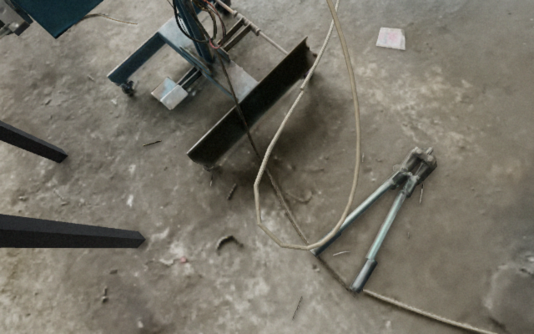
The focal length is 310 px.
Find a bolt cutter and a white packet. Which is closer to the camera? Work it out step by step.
Bolt cutter: at (394, 182), depth ≈ 109.3 cm
White packet: at (395, 39), depth ≈ 126.8 cm
Comparison: 109.3 < 126.8
Closer to the camera: bolt cutter
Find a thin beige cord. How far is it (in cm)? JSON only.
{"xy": [262, 227], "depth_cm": 37.5}
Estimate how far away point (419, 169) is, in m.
1.11
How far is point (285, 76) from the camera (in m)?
1.10
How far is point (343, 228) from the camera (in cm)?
104.8
